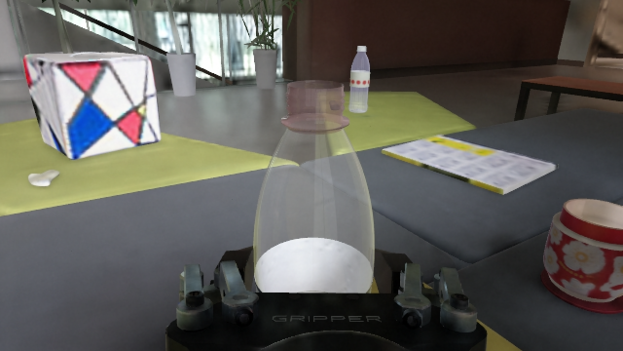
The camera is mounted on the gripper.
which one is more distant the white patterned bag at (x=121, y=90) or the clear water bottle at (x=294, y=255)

white patterned bag

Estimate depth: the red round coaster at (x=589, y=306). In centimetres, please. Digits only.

44

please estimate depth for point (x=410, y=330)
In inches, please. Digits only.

4

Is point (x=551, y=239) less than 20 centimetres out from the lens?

no

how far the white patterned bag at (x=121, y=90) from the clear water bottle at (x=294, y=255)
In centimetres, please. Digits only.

86

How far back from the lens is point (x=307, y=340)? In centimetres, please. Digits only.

9

